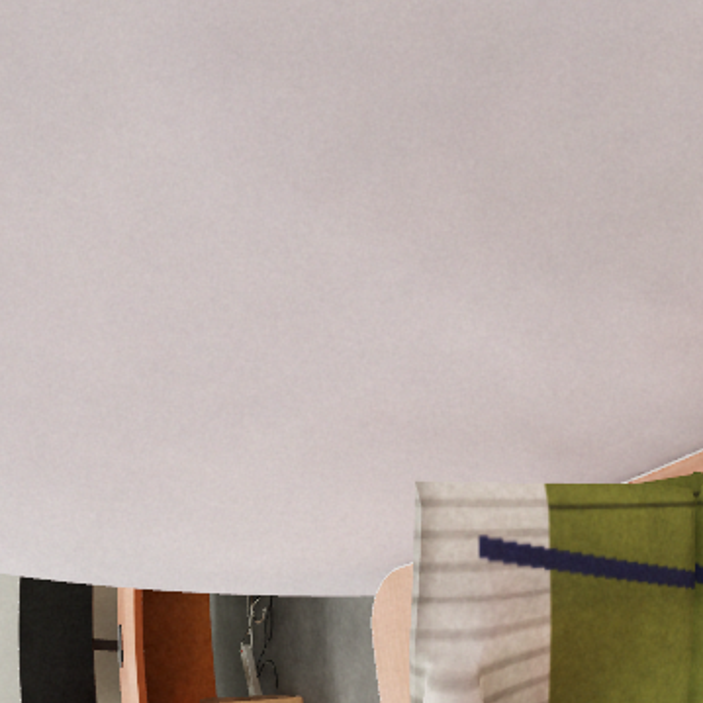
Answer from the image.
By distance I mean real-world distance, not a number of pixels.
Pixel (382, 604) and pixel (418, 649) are 28.7 centimetres apart.
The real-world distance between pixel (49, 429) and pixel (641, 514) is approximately 17.4 centimetres.
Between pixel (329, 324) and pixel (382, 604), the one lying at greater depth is pixel (382, 604).
